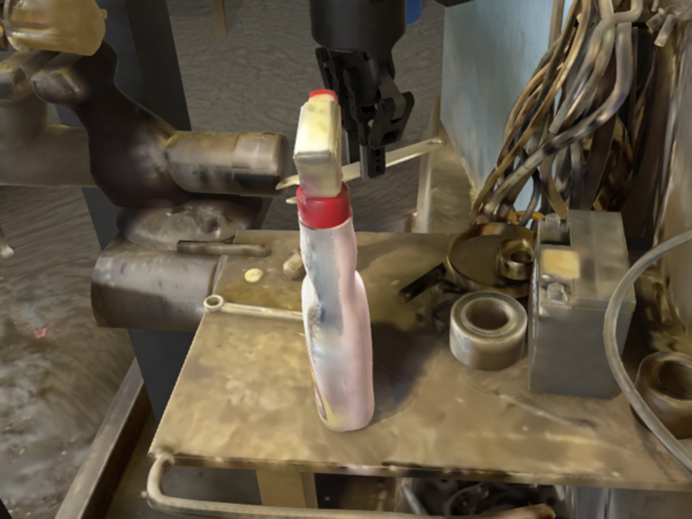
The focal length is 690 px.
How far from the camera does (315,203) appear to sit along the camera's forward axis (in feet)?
1.40

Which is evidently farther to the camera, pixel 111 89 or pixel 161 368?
pixel 161 368

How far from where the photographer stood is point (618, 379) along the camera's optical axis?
1.414 ft

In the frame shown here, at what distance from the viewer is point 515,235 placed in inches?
28.52

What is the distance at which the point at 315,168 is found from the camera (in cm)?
40.8

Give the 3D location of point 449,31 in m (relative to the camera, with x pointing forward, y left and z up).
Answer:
(1.891, -0.281, 0.623)

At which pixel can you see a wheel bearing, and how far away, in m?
(473,326), 0.577 m

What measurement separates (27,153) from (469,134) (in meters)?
1.24

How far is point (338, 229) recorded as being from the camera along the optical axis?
0.44 metres

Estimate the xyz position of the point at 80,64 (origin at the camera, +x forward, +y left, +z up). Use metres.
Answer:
(0.717, 0.274, 0.202)

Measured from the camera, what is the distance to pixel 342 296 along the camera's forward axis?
0.46m

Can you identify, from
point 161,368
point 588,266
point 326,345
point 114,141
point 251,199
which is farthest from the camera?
point 161,368

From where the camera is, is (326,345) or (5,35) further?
(5,35)

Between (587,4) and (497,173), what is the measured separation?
168mm

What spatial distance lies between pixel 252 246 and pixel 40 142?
0.27 m

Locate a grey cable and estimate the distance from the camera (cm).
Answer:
(669,242), 41.7 cm

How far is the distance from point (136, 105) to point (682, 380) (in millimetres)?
601

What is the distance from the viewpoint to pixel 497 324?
0.61 m

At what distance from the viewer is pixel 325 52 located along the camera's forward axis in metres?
0.60

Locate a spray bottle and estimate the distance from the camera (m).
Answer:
(329, 230), 0.436 m
